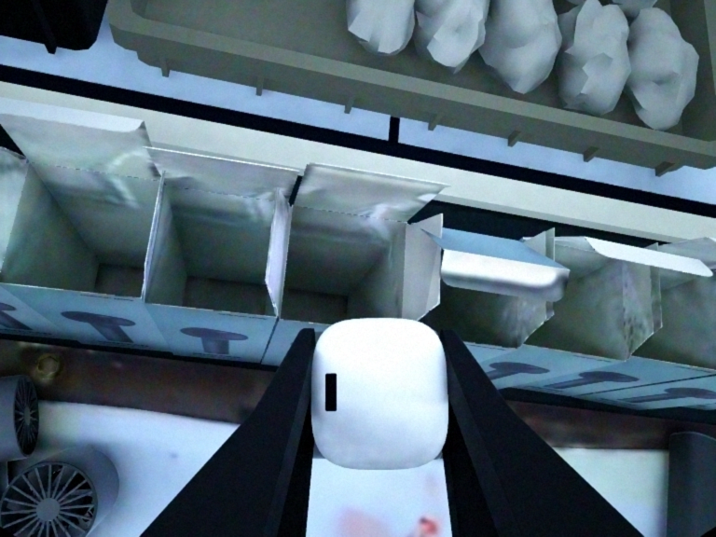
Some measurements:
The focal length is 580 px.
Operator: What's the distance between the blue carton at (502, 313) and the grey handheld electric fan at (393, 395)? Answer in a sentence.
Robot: The Euclidean distance from the blue carton at (502, 313) to the grey handheld electric fan at (393, 395) measures 24.7 centimeters.
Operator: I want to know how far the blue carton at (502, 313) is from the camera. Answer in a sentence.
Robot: In this image, the depth of the blue carton at (502, 313) is roughly 35.6 centimeters.
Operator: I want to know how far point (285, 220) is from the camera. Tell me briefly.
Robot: Point (285, 220) has a depth from the camera of 31.1 centimeters.
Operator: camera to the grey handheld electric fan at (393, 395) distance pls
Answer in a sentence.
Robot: The grey handheld electric fan at (393, 395) lies at roughly 12.3 centimeters from the camera.
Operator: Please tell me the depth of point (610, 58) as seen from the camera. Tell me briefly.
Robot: Point (610, 58) has a depth from the camera of 53.0 centimeters.
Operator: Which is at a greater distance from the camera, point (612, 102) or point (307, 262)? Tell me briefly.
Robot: For point (612, 102) versus point (307, 262), the deeper object is point (612, 102).
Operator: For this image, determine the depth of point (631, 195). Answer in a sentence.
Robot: In this image, the depth of point (631, 195) is roughly 58.8 centimeters.
